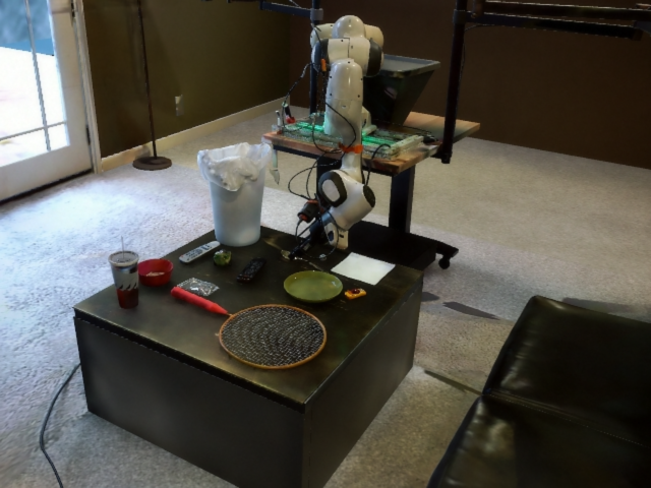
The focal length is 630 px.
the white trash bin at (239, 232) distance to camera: 2.21 m
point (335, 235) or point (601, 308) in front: point (335, 235)
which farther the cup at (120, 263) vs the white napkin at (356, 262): the white napkin
